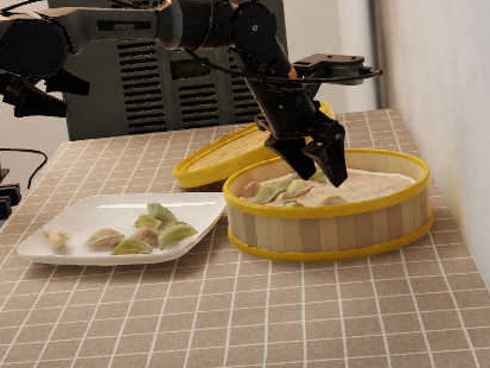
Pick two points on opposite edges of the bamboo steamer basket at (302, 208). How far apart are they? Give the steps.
Physical size ≈ 25.3 cm
Endpoints: (227, 218), (429, 194)
Size in pixels = √((429 - 227)² + (218 - 194)²) = 203 px
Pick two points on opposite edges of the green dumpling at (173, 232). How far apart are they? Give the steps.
Physical size ≈ 4.8 cm
Endpoints: (157, 241), (190, 225)
Size in pixels = √((190 - 157)² + (241 - 225)²) = 37 px
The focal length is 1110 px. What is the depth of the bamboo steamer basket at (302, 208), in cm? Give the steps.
Depth = focal length · physical size / size in pixels = 1110 · 25.3 / 203 = 138.3 cm
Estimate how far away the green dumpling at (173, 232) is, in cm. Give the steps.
Depth = focal length · physical size / size in pixels = 1110 · 4.8 / 37 = 144.0 cm
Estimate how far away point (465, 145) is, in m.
1.282
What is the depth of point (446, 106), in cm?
140.9
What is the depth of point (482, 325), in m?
1.112
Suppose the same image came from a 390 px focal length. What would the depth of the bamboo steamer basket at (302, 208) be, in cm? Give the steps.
Depth = focal length · physical size / size in pixels = 390 · 25.3 / 203 = 48.6 cm
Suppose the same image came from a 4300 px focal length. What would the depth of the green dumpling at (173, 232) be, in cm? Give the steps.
Depth = focal length · physical size / size in pixels = 4300 · 4.8 / 37 = 557.8 cm
